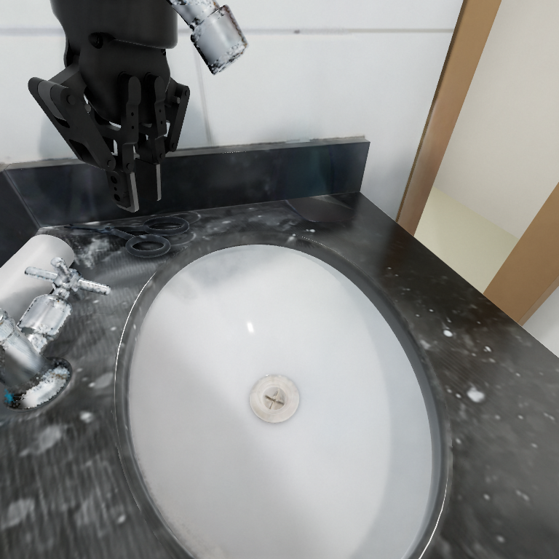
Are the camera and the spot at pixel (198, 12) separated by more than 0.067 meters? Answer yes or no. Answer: Yes
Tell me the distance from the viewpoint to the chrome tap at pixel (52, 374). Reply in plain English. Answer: The photo places the chrome tap at pixel (52, 374) at a depth of 0.196 meters.
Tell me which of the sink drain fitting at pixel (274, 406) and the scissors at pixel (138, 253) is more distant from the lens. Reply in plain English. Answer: Looking at the sink drain fitting at pixel (274, 406) and the scissors at pixel (138, 253), the one further back is the sink drain fitting.
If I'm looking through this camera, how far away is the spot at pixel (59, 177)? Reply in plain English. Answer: The distance from the camera to the spot at pixel (59, 177) is 0.331 meters.
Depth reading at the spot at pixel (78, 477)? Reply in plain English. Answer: Along the camera's viewing axis, the spot at pixel (78, 477) is 0.161 meters out.
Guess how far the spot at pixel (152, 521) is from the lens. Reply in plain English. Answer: Relative to the camera, the spot at pixel (152, 521) sits at a depth of 0.148 meters.
